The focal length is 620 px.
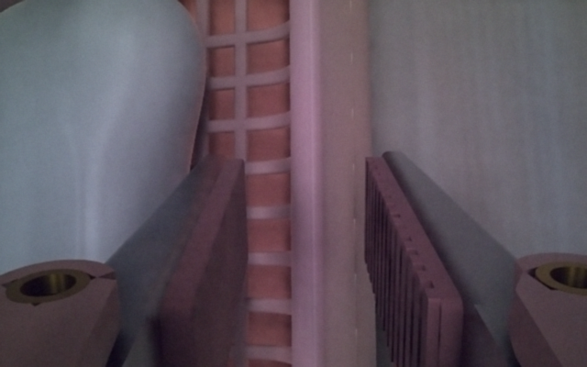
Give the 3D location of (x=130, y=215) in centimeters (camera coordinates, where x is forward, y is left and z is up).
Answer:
(10.7, 2.8, -0.5)

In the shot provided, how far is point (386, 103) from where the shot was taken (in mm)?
139

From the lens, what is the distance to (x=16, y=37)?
0.113m

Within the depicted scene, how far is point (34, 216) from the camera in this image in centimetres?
10.7

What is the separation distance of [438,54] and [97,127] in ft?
0.242

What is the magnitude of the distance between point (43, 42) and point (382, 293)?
0.239 ft

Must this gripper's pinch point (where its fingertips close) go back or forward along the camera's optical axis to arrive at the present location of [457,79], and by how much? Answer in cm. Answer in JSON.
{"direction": "forward", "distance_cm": 2.3}

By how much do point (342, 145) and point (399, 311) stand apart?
0.052 metres

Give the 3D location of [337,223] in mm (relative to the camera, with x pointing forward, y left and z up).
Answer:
(116, -8, -7)

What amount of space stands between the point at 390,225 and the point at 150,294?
1.38 inches

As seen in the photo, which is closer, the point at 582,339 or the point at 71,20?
the point at 582,339

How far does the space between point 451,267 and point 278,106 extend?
9.0cm

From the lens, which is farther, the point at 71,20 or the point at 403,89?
the point at 403,89

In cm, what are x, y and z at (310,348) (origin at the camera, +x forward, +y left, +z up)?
(10.6, -0.3, -2.8)

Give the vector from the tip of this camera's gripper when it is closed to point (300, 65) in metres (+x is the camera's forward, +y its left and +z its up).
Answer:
(0.001, 0.001, 0.026)

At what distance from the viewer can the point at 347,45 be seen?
5.00 inches

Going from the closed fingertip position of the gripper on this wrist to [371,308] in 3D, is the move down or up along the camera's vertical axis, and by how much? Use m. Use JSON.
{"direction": "down", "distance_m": 0.022}

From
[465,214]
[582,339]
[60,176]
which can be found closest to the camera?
[582,339]

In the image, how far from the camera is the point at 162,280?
0.198 ft

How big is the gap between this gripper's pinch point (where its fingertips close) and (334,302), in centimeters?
1.7

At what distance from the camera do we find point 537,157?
0.127 meters

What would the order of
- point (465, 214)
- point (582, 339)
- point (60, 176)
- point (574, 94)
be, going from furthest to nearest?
point (574, 94) > point (60, 176) > point (465, 214) > point (582, 339)

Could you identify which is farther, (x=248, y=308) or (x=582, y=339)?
(x=248, y=308)

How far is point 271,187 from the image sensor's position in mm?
145

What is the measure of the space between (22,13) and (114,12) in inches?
0.78

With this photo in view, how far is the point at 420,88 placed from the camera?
13.7 centimetres

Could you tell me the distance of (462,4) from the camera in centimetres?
13.5
